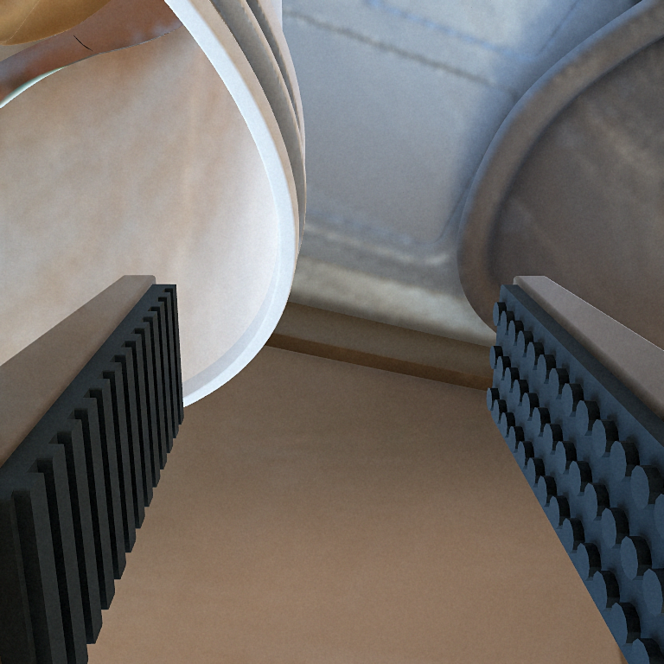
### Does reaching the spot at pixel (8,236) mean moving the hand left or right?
left

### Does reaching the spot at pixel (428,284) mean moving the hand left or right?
right

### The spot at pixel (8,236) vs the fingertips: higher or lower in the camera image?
higher

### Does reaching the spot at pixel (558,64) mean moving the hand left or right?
right

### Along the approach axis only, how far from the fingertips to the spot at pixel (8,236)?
approximately 150 millimeters

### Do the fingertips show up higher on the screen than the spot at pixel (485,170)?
no

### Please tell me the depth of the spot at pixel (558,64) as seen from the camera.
approximately 308 millimeters

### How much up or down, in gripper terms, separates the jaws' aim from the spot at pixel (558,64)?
up 44 millimeters

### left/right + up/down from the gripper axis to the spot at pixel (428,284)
right 70 millimeters, down 83 millimeters

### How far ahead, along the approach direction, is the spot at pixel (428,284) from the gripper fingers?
approximately 361 millimeters

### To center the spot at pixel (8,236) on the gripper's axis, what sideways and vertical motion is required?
left 104 millimeters, down 12 millimeters

